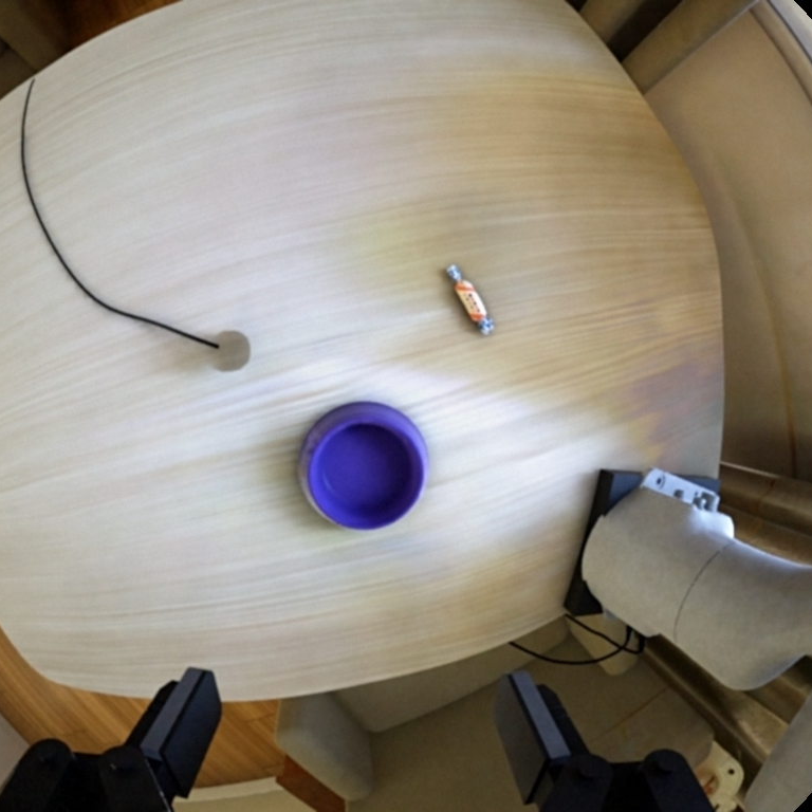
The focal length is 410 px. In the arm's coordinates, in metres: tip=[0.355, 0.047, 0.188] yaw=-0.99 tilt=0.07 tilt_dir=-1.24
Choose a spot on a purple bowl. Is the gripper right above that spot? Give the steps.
Purple bowl: at (339, 467)
Where the gripper would land: (344, 476)
Gap right in the image ~ -0.004 m
Gap up in the image ~ 0.009 m
Image right, in the arm's axes = (cos(yaw), sin(yaw)) = (cos(-0.99), sin(-0.99)) = (0.549, -0.836)
Image up, in the arm's axes = (-sin(yaw), cos(yaw)) = (0.836, 0.549)
Move = gap right * image right + gap up * image up = -0.004 * (0.549, -0.836) + 0.009 * (0.836, 0.549) = (0.005, 0.008) m
Target = tip + move = (0.355, 0.047) + (0.005, 0.008) = (0.360, 0.055) m
Length of the move = sqrt(0.005**2 + 0.008**2) = 0.009 m
Lined up (within 0.02 m)? 0.009 < 0.02, so yes
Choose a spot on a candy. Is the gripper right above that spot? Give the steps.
Candy: at (465, 295)
Where the gripper would land: (344, 476)
Gap right in the image ~ 0.109 m
Gap up in the image ~ 0.166 m
Image right, in the arm's axes = (cos(yaw), sin(yaw)) = (cos(-0.99), sin(-0.99)) = (0.549, -0.836)
Image up, in the arm's axes = (-sin(yaw), cos(yaw)) = (0.836, 0.549)
Move = gap right * image right + gap up * image up = 0.109 * (0.549, -0.836) + 0.166 * (0.836, 0.549) = (0.199, 0.000) m
Target = tip + move = (0.355, 0.047) + (0.199, 0.000) = (0.554, 0.047) m
Length of the move = sqrt(0.199**2 + 0.000**2) = 0.199 m
Lined up (within 0.02 m)? 0.199 >= 0.02, so no
